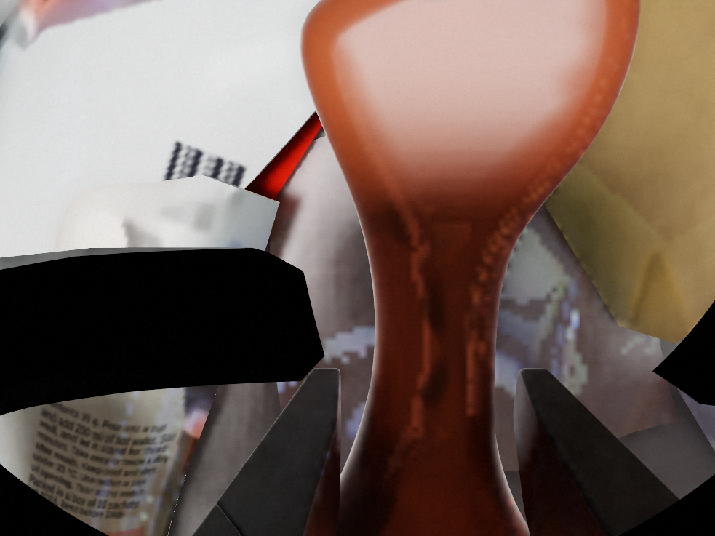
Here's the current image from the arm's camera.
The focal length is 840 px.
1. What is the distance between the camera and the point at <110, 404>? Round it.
roughly 6 inches
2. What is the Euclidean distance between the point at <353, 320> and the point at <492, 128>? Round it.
roughly 3 inches
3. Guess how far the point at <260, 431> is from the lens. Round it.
roughly 7 inches
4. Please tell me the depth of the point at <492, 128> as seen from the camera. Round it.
roughly 4 inches
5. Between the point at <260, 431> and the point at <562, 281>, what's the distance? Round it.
roughly 3 inches
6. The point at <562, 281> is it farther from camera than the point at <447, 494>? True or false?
true
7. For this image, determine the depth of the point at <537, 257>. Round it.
roughly 6 inches
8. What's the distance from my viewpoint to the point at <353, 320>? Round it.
roughly 6 inches
